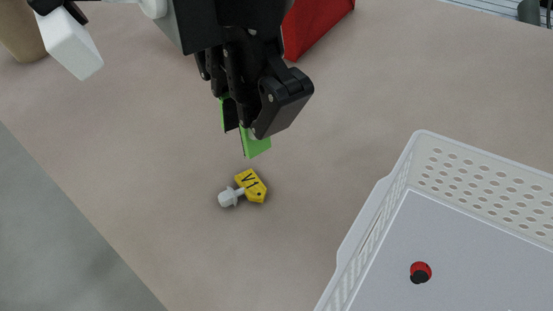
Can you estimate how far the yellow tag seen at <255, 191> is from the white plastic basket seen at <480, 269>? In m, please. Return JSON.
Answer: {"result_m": 0.213}
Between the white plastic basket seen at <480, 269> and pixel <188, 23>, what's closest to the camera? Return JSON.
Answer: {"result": "pixel <188, 23>"}
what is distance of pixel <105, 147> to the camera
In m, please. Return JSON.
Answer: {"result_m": 0.431}
